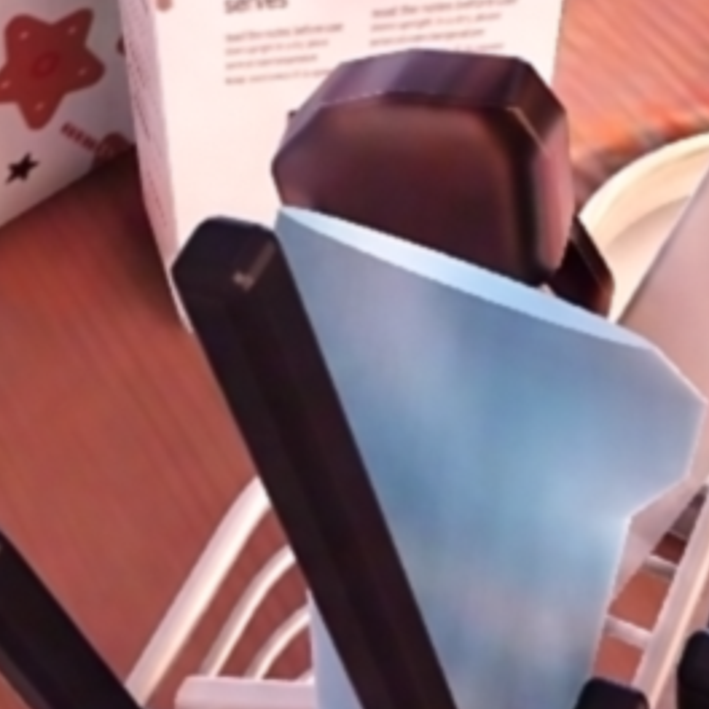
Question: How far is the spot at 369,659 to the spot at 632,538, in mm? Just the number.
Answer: 150

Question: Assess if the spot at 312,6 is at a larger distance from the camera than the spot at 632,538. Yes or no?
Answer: yes

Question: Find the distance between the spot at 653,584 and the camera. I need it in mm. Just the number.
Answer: 346

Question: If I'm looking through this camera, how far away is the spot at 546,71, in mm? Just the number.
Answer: 330

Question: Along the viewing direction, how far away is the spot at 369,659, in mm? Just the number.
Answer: 95

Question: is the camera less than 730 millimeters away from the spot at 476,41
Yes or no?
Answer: yes

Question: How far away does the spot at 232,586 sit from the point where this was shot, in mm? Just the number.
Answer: 346

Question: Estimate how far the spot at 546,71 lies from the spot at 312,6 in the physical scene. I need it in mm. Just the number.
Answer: 50

